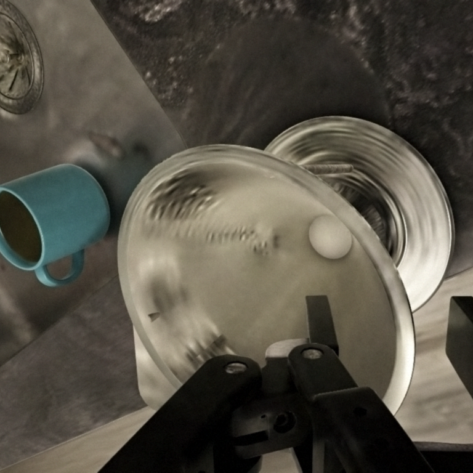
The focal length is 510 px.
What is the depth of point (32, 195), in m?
0.452
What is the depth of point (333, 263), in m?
0.222
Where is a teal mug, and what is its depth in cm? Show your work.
Location: (16, 208)
Edges: (32, 173), (71, 282)
Span in the image = √((71 − 32)² + (282 − 173)²) = 116 px
True span ≈ 10.9 cm
Distance from the camera = focal length × true span / span in the image = 510 × 10.9 / 116 = 47.9 cm
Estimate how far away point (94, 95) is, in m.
0.481
